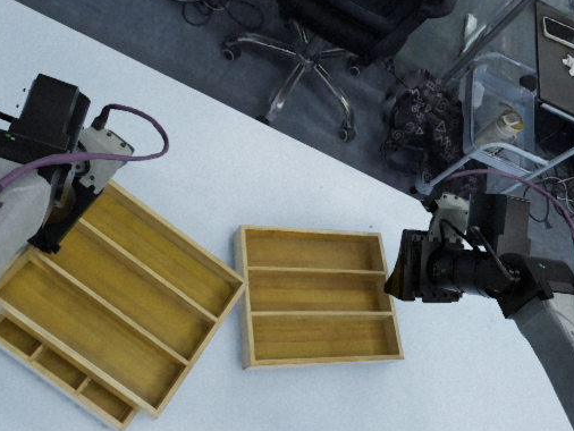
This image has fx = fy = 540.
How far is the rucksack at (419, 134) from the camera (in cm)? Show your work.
Physical size ≈ 37.3 cm
Opposite edges: (387, 162), (461, 100)
Size in the image = √((461 − 387)² + (162 − 100)²) = 97 px
Distance = focal length × physical size / size in the image = 540 × 37.3 / 97 = 207.6 cm
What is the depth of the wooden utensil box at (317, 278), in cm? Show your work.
Physical size ≈ 21.5 cm
Opposite edges: (315, 229), (321, 366)
Size in the image = √((321 − 315)² + (366 − 229)²) = 137 px
Distance = focal length × physical size / size in the image = 540 × 21.5 / 137 = 84.7 cm
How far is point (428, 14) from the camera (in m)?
1.45
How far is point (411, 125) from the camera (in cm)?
182.2
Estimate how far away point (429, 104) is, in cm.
184.5
